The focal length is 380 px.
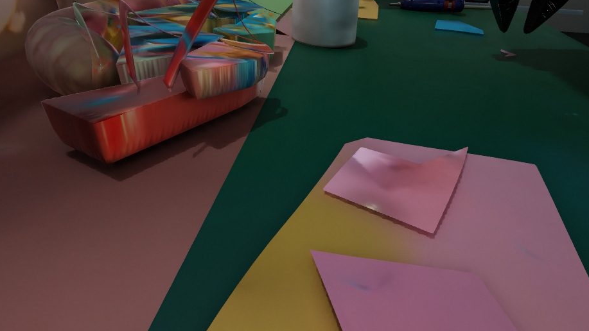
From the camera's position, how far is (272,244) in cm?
17.3

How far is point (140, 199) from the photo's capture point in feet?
0.67

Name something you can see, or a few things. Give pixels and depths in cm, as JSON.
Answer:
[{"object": "pink sheet", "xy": [359, 177], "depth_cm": 21.5}, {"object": "blue hot glue gun", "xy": [440, 3], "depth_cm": 64.8}, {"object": "paper handbag", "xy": [126, 120], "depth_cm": 21.6}, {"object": "blue paper scrap", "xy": [438, 25], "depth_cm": 57.0}]

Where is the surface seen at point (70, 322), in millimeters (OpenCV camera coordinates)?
(-83, 59, 143)

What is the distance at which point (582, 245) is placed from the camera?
183mm

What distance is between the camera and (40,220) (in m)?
0.19

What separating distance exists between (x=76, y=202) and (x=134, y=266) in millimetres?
62

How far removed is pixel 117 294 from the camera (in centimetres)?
15.4

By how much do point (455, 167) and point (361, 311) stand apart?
129 millimetres

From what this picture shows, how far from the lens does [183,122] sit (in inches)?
9.90

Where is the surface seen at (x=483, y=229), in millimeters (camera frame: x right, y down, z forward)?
(95, 32, 187)

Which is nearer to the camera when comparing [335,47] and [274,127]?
[274,127]

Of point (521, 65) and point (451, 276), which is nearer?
point (451, 276)

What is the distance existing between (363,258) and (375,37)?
1.345 ft

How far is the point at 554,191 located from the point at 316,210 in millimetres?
147

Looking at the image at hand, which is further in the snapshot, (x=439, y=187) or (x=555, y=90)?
(x=555, y=90)

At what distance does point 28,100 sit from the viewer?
0.30 meters

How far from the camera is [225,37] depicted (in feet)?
1.11
